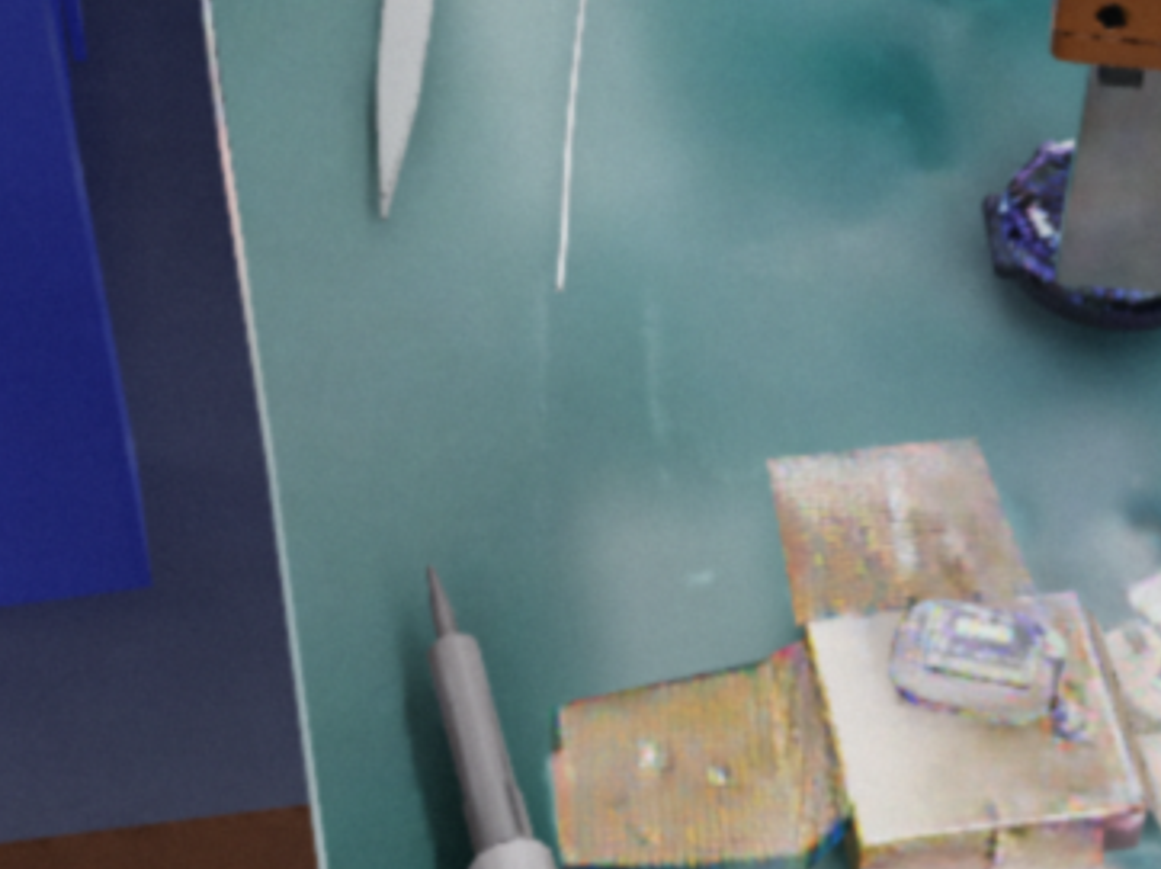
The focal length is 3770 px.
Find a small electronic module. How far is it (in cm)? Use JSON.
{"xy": [944, 662], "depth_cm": 61.7}
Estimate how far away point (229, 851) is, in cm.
118.0
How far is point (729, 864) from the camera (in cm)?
60.3
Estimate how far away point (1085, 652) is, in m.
0.628
